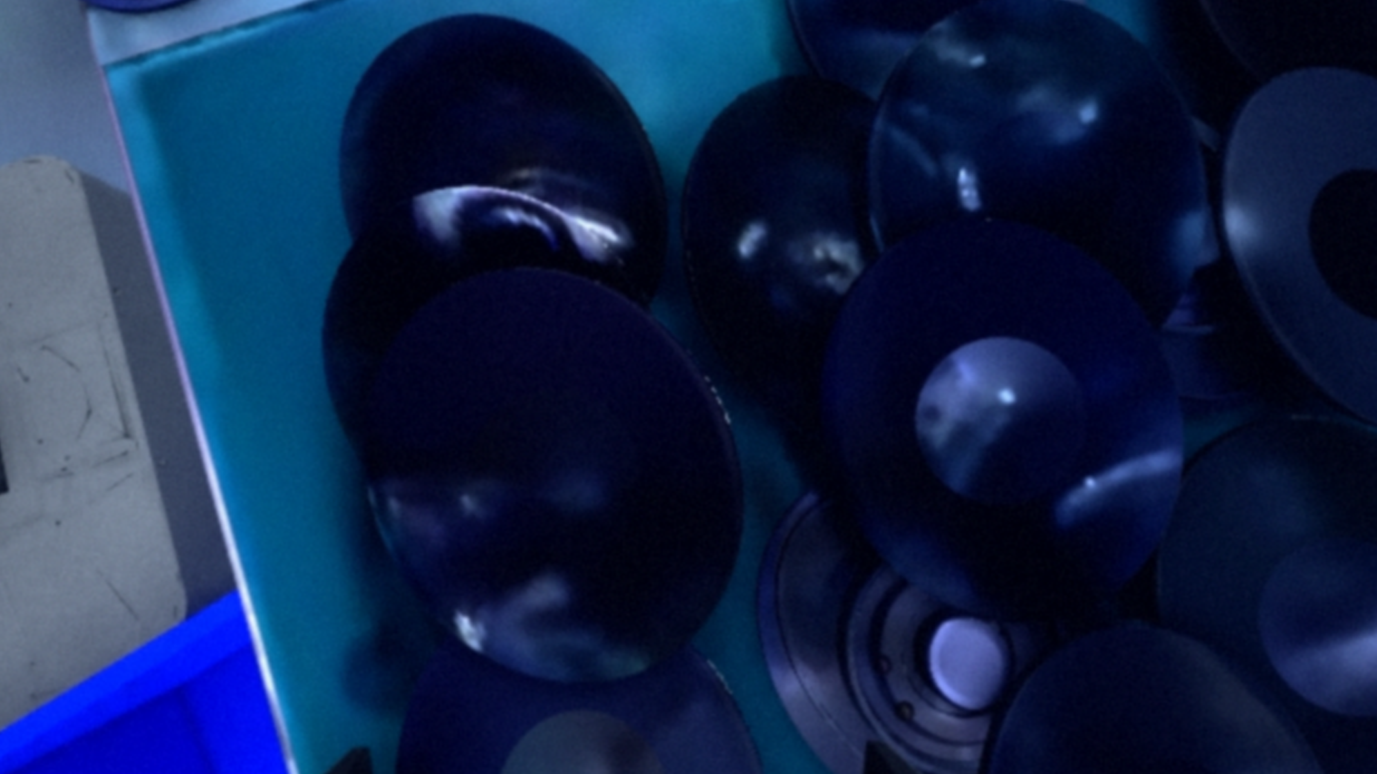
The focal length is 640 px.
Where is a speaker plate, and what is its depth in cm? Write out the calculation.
Pixel: (1353, 184)
Endpoints: (1341, 69), (1341, 412)
Size in pixels = 412 - 69 = 343 px
Physical size ~ 7.5 cm
Depth = focal length * physical size / size in pixels = 640 * 7.5 / 343 = 14.0 cm
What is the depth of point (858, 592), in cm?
13.0
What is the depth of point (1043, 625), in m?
0.131
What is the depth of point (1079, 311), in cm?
12.5
